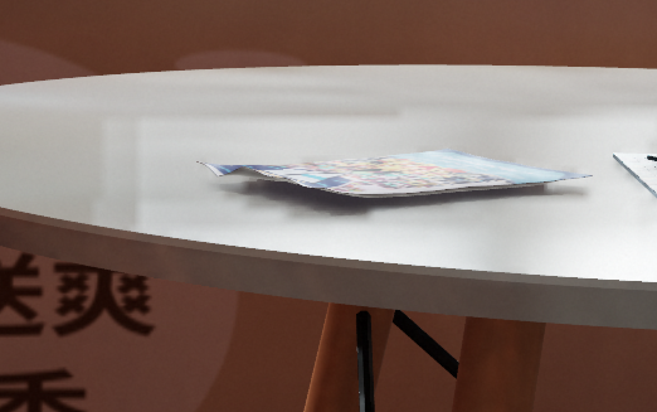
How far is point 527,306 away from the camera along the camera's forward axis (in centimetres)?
89.8

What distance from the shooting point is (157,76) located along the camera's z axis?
152.3cm

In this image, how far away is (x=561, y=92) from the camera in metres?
1.50

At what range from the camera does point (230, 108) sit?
136.4cm

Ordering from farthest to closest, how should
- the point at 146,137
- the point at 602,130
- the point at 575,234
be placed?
1. the point at 602,130
2. the point at 146,137
3. the point at 575,234

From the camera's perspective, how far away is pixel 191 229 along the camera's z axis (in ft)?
3.16

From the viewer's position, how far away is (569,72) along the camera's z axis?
1618 millimetres

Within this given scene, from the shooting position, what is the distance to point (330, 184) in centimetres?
104.6

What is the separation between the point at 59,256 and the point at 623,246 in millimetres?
209

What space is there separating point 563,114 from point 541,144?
136 mm

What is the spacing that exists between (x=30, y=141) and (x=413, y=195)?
21.9 cm

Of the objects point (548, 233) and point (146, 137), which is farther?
point (146, 137)

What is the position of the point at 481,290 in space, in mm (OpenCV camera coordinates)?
(51, 28, 898)

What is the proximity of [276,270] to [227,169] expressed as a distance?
6.46 inches

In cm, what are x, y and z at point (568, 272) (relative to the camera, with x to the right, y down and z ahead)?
(8.0, 2.2, 89.4)

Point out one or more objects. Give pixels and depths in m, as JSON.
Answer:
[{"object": "colourful puzzle packet", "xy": [448, 178], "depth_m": 1.081}]

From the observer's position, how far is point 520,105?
4.665 feet

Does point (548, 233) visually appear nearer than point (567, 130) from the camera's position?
Yes
